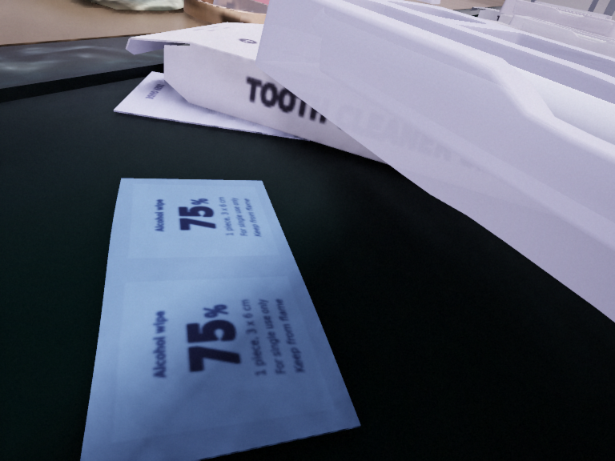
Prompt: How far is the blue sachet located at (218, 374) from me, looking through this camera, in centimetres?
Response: 9

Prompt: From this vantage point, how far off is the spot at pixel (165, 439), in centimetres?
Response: 7

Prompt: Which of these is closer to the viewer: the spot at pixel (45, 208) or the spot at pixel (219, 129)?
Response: spot at pixel (45, 208)

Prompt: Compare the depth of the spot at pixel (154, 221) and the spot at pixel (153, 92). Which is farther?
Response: spot at pixel (153, 92)

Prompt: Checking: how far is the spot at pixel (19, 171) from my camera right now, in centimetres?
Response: 14

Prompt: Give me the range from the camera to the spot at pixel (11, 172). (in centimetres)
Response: 14

